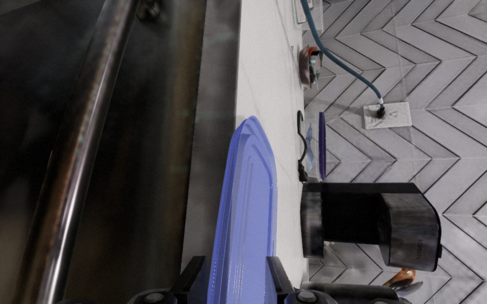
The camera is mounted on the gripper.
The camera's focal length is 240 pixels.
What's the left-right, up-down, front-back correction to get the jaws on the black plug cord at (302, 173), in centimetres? The three-part move needed to put the fingertips on the black plug cord at (302, 173) is 13 centimeters to the right, 5 centimeters up and 41 centimeters forward.
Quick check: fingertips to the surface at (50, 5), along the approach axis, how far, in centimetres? The along-axis distance from the fingertips to the surface at (50, 5) works out to 18 centimeters.
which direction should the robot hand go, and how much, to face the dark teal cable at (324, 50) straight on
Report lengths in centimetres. For the TCP to aim directly at the dark teal cable at (324, 50), the required in-plane correction is 15 centimeters to the right and 28 centimeters up.
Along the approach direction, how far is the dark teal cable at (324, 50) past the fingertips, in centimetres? The approach-axis offset between the TCP and the dark teal cable at (324, 50) is 31 centimeters.
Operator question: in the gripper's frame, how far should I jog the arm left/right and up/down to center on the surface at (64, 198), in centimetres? Aligning the claw with the surface at (64, 198) in the tool frame takes 10 centimeters to the left and 3 centimeters up.
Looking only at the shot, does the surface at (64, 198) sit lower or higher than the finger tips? The surface at (64, 198) is higher in the shot.
